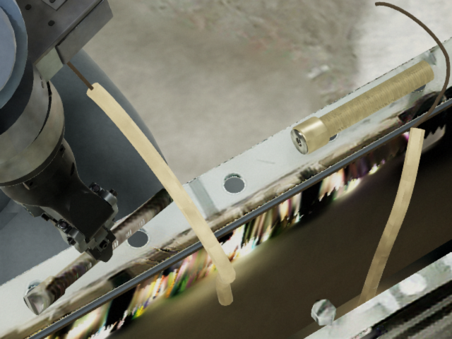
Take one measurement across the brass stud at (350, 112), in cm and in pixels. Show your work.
Physical size: about 12.1 cm
Opposite edges: (294, 144), (431, 67)
Apparent size = sqrt((431 - 294)^2 + (144 - 67)^2) = 157 px
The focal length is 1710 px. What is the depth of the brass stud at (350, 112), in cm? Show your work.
Depth = focal length * physical size / apparent size = 1710 * 12.1 / 157 = 131.8 cm
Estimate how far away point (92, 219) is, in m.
1.040
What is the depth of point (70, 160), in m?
1.031
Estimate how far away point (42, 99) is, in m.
0.946
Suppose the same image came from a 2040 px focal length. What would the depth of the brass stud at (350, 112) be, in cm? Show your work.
Depth = focal length * physical size / apparent size = 2040 * 12.1 / 157 = 157.2 cm
